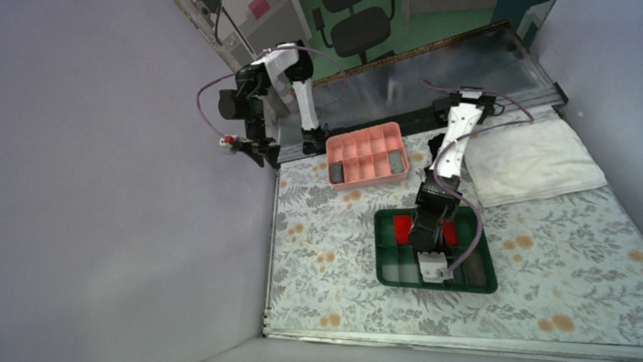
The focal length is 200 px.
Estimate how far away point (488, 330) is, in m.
0.565
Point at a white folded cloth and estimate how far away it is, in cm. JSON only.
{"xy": [512, 164], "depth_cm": 68.5}
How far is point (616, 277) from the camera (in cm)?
52.4
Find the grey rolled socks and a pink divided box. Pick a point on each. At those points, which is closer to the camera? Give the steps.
Grey rolled socks: pixel (392, 156), depth ≈ 79.7 cm
Pink divided box: pixel (368, 153), depth ≈ 90.9 cm
Comparison: 79.7 < 90.9
Closer: grey rolled socks
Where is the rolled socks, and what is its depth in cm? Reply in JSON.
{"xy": [474, 266], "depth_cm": 57.9}
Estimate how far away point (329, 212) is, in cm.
86.2
